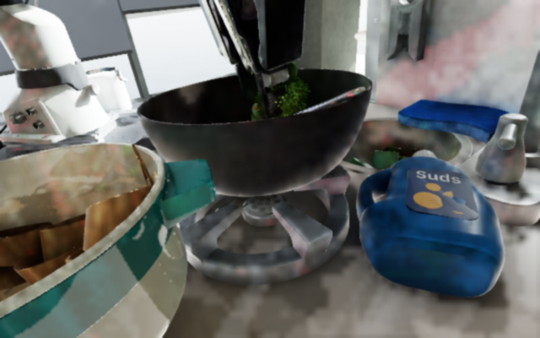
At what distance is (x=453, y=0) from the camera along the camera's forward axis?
33.5 centimetres

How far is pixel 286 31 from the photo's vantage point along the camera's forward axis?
0.567 feet

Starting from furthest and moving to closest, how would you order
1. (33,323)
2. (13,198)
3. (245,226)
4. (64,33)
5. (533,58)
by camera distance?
(64,33) > (533,58) > (245,226) > (13,198) > (33,323)

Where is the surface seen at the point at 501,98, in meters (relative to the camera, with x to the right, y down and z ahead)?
(0.268, -0.082, 0.332)

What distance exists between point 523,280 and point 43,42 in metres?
0.750

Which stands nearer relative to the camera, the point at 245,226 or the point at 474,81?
the point at 245,226

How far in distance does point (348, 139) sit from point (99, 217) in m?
0.141

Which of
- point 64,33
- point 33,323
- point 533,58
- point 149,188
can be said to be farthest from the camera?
point 64,33

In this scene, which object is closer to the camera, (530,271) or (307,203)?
(530,271)

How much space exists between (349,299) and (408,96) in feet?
1.160

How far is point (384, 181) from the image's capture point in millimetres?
213

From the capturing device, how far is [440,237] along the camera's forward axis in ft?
0.450

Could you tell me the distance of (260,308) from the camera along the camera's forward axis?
15.7 centimetres

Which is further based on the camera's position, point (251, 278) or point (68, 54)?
point (68, 54)

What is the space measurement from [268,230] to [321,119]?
99mm

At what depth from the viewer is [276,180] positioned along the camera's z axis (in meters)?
0.172

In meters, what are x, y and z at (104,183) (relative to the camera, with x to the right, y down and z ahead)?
(-0.097, 0.009, 0.168)

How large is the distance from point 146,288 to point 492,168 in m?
0.225

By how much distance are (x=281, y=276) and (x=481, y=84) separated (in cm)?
34.3

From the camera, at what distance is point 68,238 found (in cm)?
14.8

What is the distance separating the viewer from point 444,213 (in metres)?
0.150

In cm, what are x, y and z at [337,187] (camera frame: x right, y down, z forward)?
(5.3, 1.4, 22.3)

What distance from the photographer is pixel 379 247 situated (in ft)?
0.491
